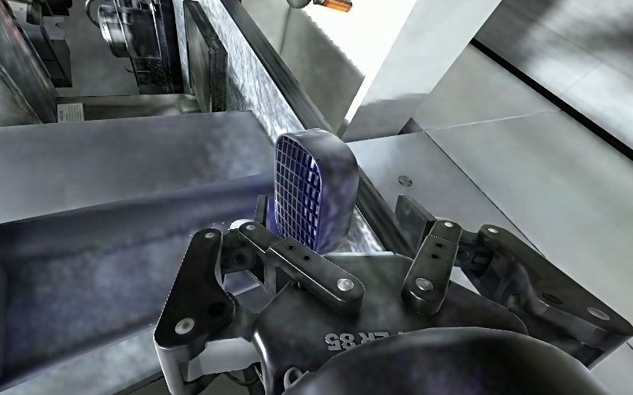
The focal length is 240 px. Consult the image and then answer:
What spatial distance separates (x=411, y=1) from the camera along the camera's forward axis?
22.9 centimetres

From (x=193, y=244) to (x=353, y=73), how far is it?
1.467 ft

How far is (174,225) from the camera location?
28.6 cm

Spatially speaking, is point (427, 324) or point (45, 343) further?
point (45, 343)

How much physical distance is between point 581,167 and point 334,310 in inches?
26.18

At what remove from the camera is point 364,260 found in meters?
0.099

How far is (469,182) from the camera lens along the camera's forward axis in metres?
0.350

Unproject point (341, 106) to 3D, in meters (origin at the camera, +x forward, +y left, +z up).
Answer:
(0.493, -0.042, 0.181)

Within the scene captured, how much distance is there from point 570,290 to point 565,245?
339 mm

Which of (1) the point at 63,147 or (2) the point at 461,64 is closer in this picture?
(1) the point at 63,147

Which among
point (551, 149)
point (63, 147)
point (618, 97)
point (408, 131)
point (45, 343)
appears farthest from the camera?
point (618, 97)

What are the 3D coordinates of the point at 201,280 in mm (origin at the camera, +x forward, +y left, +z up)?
(78, 42, -30)

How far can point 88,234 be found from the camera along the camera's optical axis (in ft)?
0.760

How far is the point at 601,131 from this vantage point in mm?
674

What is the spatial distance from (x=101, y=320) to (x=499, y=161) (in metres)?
0.577

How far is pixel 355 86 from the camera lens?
1.487 ft

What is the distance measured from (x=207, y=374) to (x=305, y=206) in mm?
176

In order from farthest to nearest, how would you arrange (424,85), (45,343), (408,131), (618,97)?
(618,97)
(408,131)
(424,85)
(45,343)

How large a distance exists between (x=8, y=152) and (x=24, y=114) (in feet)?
0.712

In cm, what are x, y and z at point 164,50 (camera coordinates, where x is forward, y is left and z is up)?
(107.6, 73.6, 69.6)

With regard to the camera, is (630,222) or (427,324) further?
(630,222)

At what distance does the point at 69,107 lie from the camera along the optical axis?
476mm

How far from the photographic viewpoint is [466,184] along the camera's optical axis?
34.5 cm
